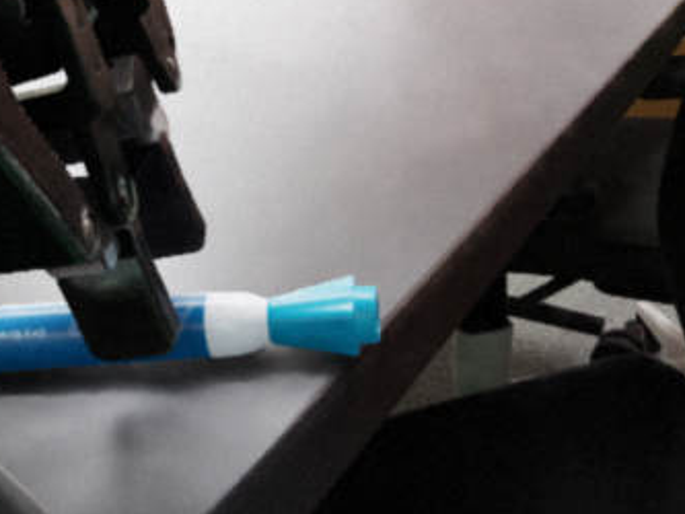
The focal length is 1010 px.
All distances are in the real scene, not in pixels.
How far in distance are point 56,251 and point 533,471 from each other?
1.830ft

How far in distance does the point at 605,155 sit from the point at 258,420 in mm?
1139

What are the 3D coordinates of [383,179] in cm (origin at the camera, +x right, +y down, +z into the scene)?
(1.6, -3.0, 39.1)

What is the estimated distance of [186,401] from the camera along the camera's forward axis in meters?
0.255

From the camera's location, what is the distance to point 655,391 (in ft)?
2.568

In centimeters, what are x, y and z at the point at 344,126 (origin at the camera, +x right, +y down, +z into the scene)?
(0.1, -5.9, 46.2)

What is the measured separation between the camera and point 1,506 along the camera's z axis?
200 millimetres

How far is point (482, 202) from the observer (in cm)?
35.9

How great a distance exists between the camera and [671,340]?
1423 mm

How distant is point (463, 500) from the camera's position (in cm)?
67.6

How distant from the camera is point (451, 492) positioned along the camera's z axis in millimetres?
685

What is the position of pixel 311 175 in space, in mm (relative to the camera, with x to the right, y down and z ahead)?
(-12, -32, 404)

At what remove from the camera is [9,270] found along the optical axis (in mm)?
202

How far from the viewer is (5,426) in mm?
253
